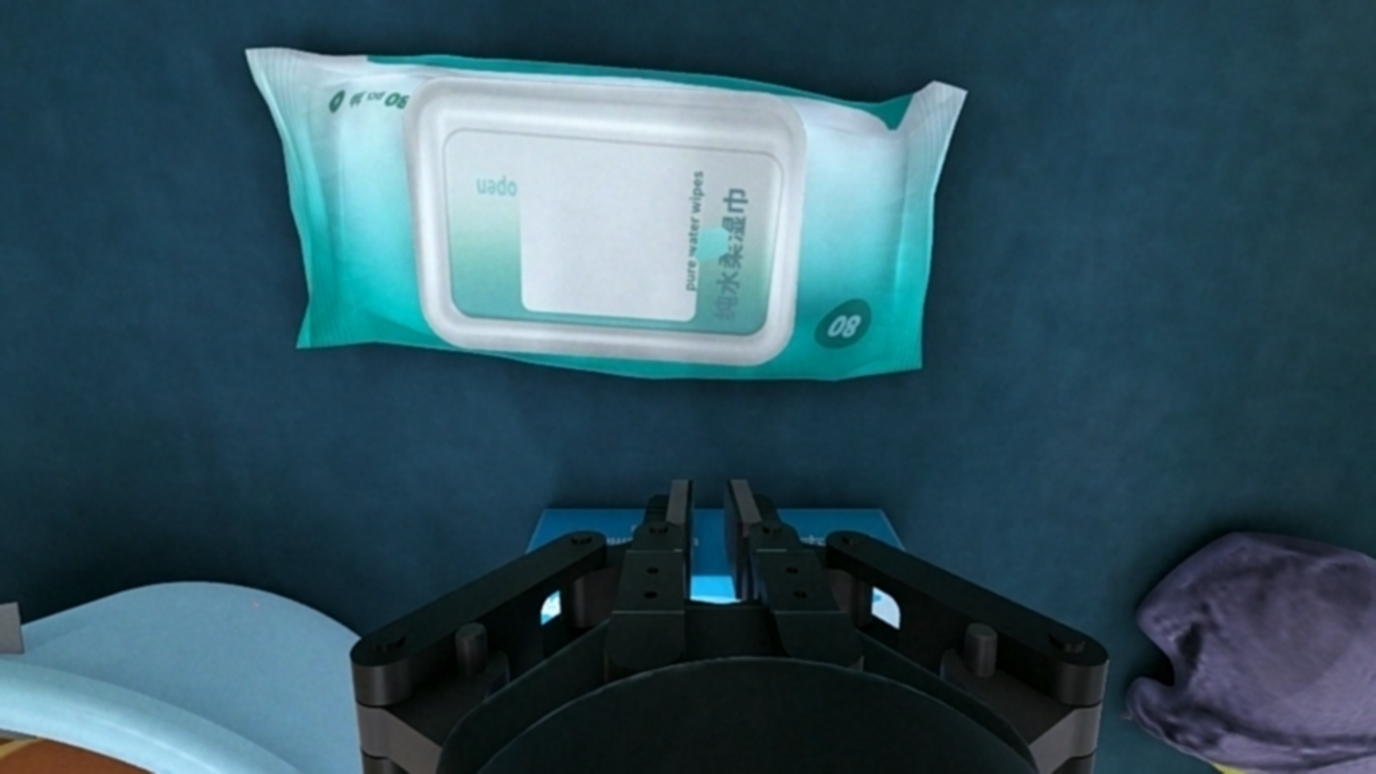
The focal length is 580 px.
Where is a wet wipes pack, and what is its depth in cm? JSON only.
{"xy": [664, 274], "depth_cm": 15.7}
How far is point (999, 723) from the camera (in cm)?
8.3
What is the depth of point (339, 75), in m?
0.172
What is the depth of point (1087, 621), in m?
0.264
